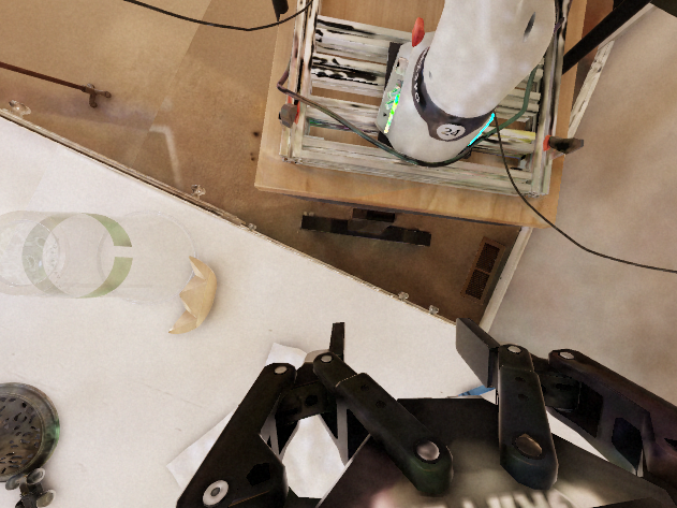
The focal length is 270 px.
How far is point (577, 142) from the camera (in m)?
0.426
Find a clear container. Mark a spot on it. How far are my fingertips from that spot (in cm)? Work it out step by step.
Where the fingertips would meet: pixel (399, 331), depth ~ 16.7 cm
Clear container: pixel (30, 244), depth ~ 16.6 cm
Forward = object depth - fingertip depth = 16.6 - 16.7 = -0.1 cm
Right of the fingertips ~ -22.9 cm
Down from the fingertips ~ -5.4 cm
Straight-line distance = sqrt(forward**2 + right**2 + down**2) = sqrt((-0.1)**2 + (-22.9)**2 + (-5.4)**2) = 23.5 cm
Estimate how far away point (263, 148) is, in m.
0.498
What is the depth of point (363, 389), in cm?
8.7
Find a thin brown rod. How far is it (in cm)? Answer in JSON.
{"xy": [89, 90], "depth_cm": 121.3}
